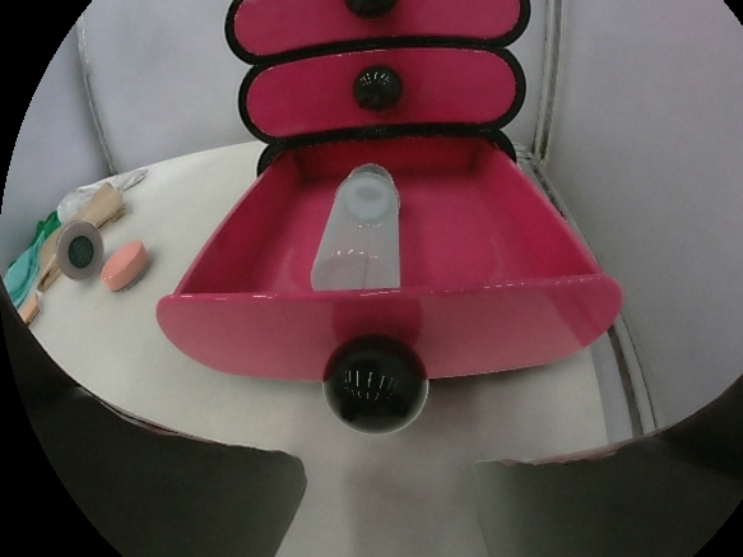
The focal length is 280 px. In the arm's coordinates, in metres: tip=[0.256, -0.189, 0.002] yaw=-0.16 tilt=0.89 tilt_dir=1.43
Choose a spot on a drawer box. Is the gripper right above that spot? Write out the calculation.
Drawer box: pixel (431, 111)
Where the gripper would land: (391, 471)
Gap right in the image ~ 0.024 m
Gap up in the image ~ 0.176 m
Image right, in the arm's axes = (cos(yaw), sin(yaw)) = (cos(-0.16), sin(-0.16)) = (0.987, -0.159)
Image up, in the arm's axes = (-sin(yaw), cos(yaw)) = (0.159, 0.987)
Move = gap right * image right + gap up * image up = 0.024 * (0.987, -0.159) + 0.176 * (0.159, 0.987) = (0.052, 0.170) m
New position = tip + move = (0.256, -0.189) + (0.052, 0.170) = (0.308, -0.019) m
Length of the move = sqrt(0.052**2 + 0.170**2) = 0.178 m
Lined up (within 0.02 m)? 0.178 >= 0.02, so no
